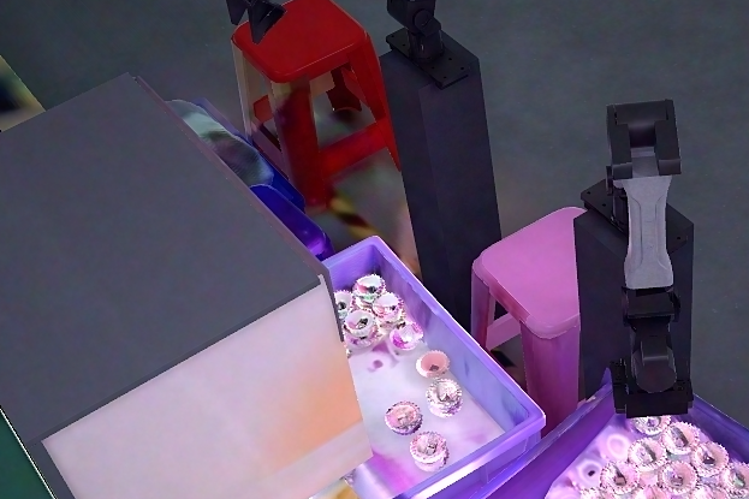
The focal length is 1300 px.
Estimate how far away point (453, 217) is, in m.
2.707
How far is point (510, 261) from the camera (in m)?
2.570
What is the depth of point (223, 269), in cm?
162.6
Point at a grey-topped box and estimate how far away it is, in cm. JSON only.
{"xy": [162, 413], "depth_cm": 158.6}
